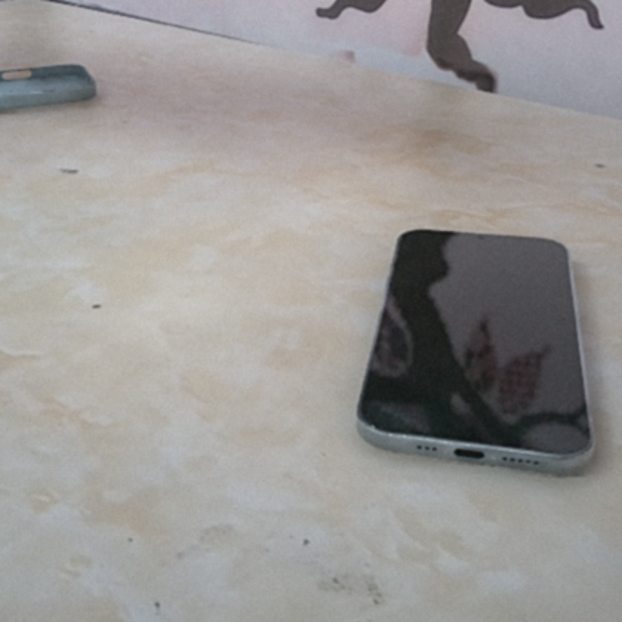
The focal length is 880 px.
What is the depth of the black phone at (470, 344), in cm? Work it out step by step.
Physical span ~ 7.1 cm
Edges: (374, 331), (584, 360)
Span in the image = sqrt((584 - 374)**2 + (360 - 331)**2) = 212 px
Distance = focal length * physical span / span in the image = 880 * 7.1 / 212 = 29.5 cm
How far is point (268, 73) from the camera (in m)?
0.68
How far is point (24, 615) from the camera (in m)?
0.22
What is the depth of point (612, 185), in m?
0.46
